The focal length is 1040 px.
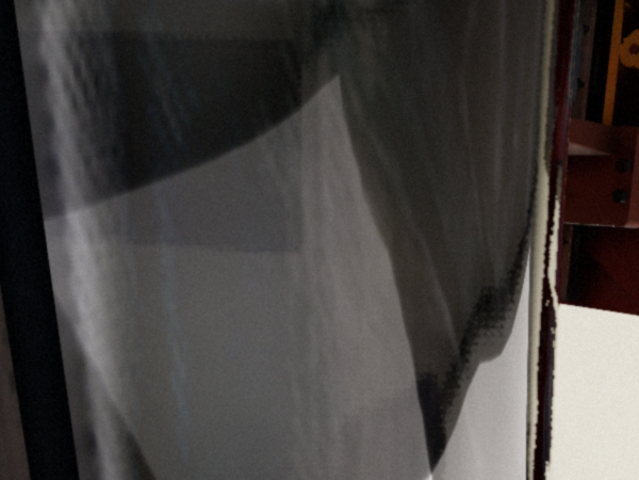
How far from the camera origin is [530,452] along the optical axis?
11.3cm

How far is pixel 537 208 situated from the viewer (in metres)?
0.10

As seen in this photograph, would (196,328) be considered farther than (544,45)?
No

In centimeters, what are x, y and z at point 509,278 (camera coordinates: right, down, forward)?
(1.8, 0.4, 9.9)

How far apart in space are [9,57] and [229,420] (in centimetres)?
3.0

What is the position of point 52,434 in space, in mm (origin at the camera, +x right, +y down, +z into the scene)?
(-20, 15, 78)

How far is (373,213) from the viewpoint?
8.1 cm

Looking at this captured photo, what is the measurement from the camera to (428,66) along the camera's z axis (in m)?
0.08

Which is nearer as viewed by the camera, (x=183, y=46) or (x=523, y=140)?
(x=183, y=46)

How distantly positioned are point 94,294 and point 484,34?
3.9 centimetres

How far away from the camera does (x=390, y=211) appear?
0.269 ft

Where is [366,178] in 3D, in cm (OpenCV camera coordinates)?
(0.4, -0.5, 7.9)

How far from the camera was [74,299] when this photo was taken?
66 mm

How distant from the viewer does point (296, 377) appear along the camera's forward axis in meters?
0.08

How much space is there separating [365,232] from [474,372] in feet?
0.08

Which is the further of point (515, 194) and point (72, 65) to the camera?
point (515, 194)

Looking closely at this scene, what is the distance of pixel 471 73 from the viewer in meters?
0.09

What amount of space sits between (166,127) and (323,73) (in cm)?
1.3

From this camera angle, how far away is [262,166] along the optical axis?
2.82 inches
